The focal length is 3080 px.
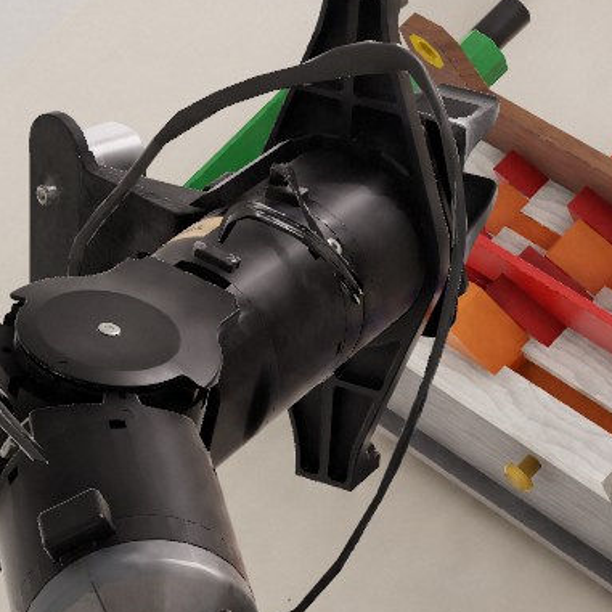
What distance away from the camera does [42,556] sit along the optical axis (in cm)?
71.7

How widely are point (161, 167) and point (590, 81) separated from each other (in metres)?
0.204

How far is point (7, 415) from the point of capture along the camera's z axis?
72.8cm

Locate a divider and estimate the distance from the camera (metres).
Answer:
(535,309), 1.160 metres

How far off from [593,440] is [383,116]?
26.8cm

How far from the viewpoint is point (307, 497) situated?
126.6 centimetres

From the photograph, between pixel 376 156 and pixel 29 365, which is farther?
pixel 376 156

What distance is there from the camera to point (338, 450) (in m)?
0.938

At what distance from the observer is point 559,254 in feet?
3.831

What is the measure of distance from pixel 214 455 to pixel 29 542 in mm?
94

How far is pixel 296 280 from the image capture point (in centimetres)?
83.5

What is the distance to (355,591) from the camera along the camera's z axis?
1.228 metres

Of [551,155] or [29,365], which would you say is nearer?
[29,365]

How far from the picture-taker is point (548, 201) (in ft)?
3.928

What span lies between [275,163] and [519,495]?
35.4 centimetres

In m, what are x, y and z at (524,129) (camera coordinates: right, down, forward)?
(0.084, -0.068, 1.182)

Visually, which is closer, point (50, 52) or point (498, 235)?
point (498, 235)

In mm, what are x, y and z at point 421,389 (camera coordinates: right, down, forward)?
(29, 21, 785)
